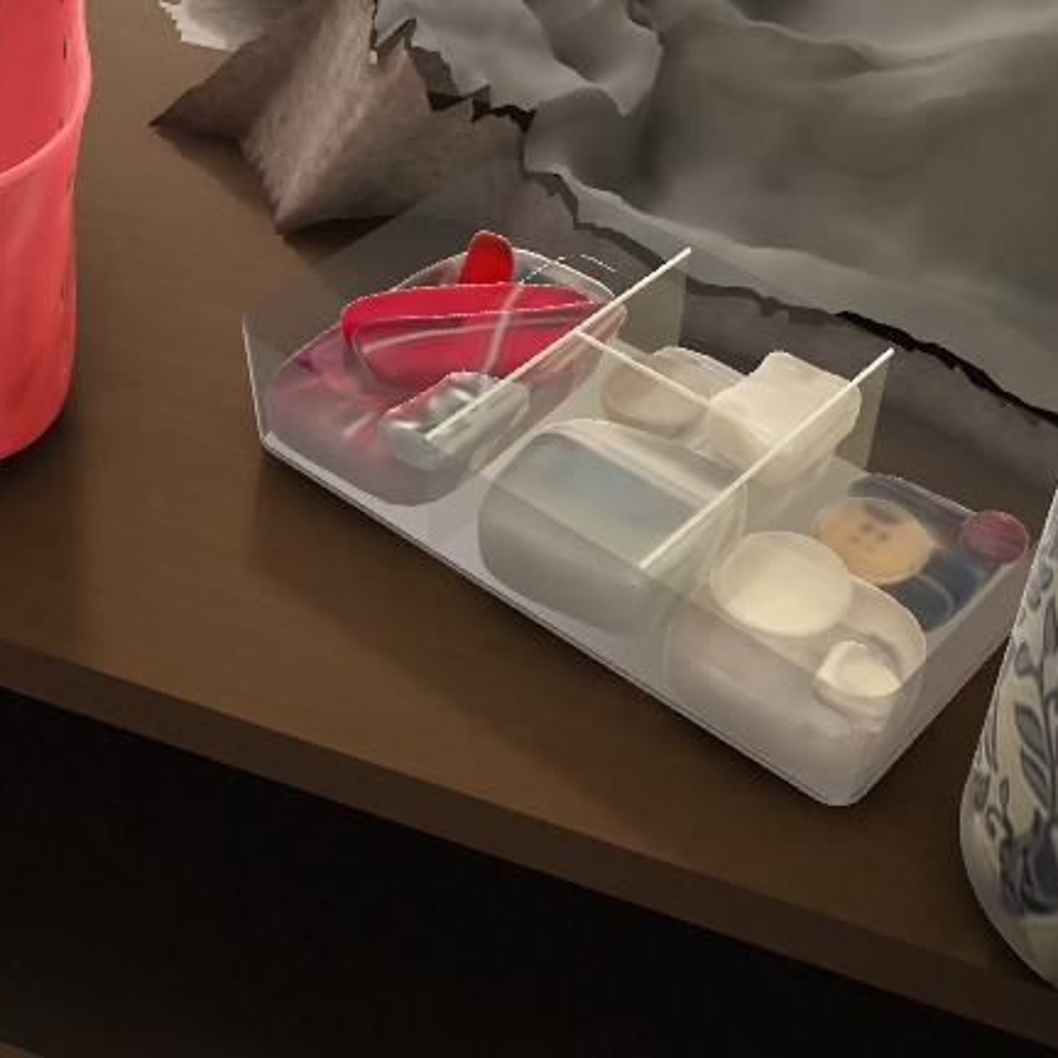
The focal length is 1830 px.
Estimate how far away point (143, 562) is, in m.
0.385
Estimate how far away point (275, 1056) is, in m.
0.600
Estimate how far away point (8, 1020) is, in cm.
65.2
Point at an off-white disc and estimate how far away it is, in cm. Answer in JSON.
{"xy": [777, 569], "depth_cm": 36.3}
